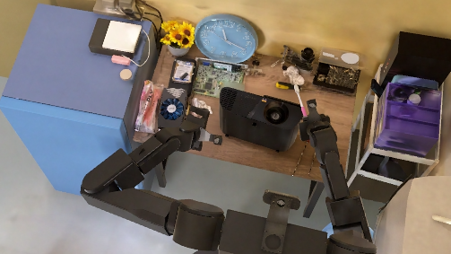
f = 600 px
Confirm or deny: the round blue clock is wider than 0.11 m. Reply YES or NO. YES
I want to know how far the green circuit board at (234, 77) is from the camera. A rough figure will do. Approximately 2.4 m
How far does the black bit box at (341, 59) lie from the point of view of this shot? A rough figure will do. Approximately 2.3 m
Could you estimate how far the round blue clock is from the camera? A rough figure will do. Approximately 2.4 m
